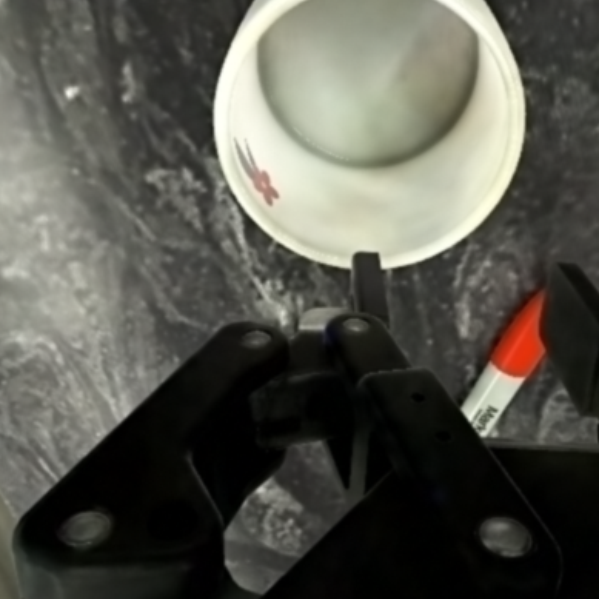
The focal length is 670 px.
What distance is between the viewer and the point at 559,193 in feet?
0.976

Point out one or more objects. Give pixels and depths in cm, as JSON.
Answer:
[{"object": "red capped marker pen", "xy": [491, 391], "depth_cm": 34.0}, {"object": "white mug", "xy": [378, 42], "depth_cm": 26.5}]

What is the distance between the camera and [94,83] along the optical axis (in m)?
0.291

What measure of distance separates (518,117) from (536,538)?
0.134m

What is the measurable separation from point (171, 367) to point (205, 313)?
4.1cm

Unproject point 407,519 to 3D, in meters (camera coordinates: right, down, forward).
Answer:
(0.014, 0.028, 0.086)

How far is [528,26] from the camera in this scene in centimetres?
26.1

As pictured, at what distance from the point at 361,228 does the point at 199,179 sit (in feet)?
0.360

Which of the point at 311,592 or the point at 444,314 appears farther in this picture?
the point at 444,314

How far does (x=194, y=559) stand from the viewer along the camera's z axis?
7.9 cm

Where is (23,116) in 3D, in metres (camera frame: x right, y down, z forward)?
(-0.123, -0.083, 0.302)

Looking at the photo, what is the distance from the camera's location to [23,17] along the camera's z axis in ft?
0.917

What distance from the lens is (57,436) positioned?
404mm

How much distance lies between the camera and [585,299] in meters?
0.143

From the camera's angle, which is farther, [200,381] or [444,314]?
[444,314]

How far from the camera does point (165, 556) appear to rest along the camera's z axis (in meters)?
0.078

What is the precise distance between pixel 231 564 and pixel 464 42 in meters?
0.354
